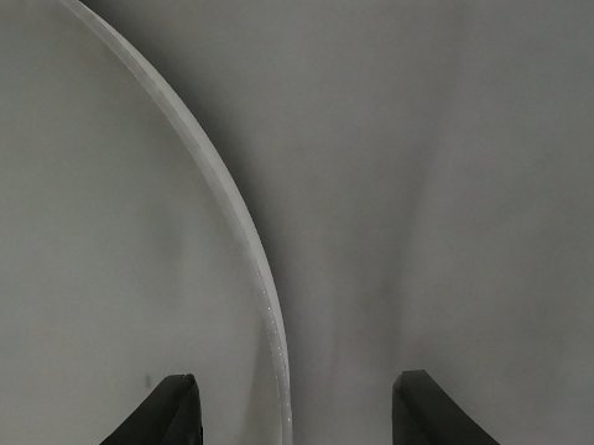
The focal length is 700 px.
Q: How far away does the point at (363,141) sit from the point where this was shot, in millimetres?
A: 125 millimetres
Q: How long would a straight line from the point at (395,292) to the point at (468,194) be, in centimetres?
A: 2.4 centimetres
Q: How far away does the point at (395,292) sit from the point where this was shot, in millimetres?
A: 131 millimetres
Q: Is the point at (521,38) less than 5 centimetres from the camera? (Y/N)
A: N
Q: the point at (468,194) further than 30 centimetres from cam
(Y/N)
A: N
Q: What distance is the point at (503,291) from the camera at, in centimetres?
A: 12.3 centimetres
